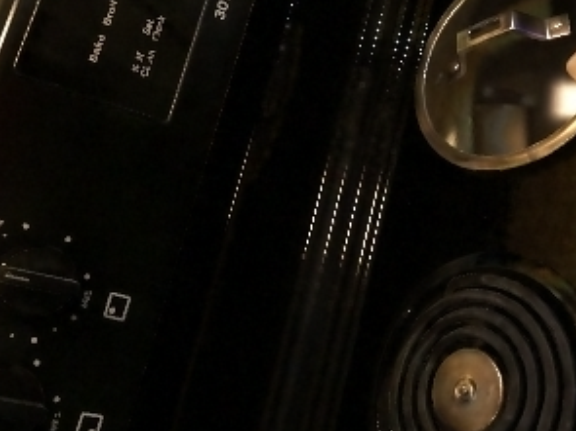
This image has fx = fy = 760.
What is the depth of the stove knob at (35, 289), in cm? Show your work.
Real size ≈ 4.1 cm
Opposite edges: (35, 244), (35, 315)
Size in pixels = 315 - 244 = 71 px
Distance from the camera = focal length × real size / size in pixels = 760 × 4.1 / 71 = 43.9 cm
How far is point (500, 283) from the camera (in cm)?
48.7
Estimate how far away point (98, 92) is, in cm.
47.9
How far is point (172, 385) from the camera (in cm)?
54.4
